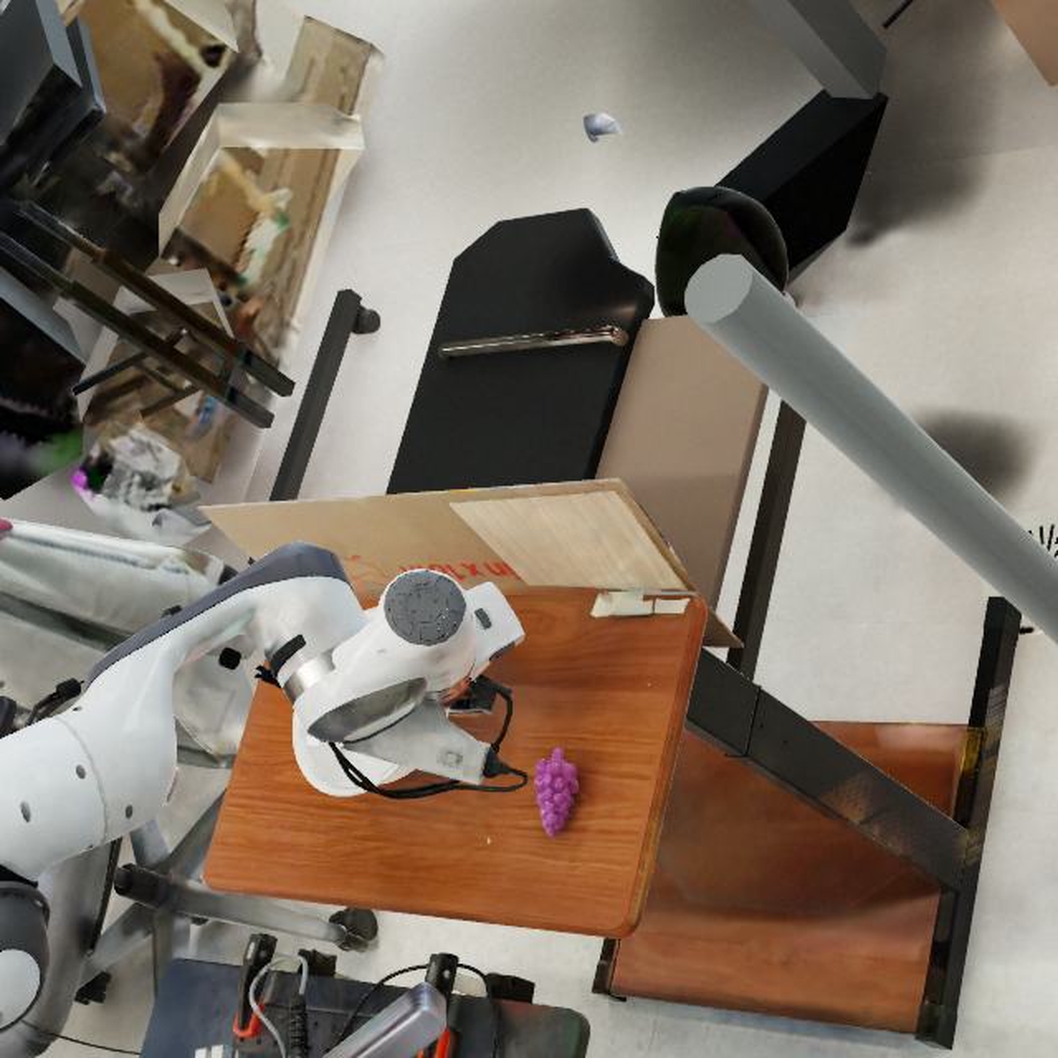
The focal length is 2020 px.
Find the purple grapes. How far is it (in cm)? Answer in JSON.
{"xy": [557, 800], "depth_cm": 194.3}
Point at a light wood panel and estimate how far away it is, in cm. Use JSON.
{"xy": [534, 546], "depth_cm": 204.5}
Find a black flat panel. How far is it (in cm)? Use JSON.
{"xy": [543, 281], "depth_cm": 248.1}
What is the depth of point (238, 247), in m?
3.778
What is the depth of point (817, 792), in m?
2.204
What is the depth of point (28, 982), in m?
1.516
